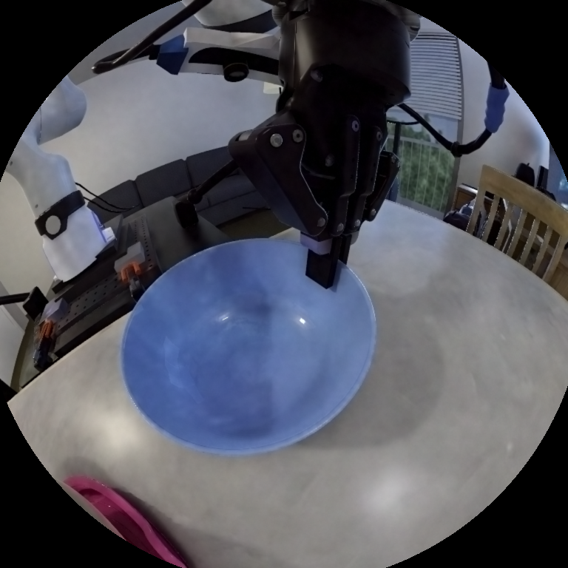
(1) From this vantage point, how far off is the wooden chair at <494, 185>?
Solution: ~40 cm
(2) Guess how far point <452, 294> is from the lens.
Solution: ~19 cm
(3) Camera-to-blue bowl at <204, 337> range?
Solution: ~16 cm
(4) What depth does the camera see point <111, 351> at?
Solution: ~18 cm
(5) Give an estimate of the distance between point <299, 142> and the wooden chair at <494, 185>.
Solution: ~85 cm
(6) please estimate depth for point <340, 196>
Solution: ~10 cm
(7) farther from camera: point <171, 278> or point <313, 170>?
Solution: point <171, 278>
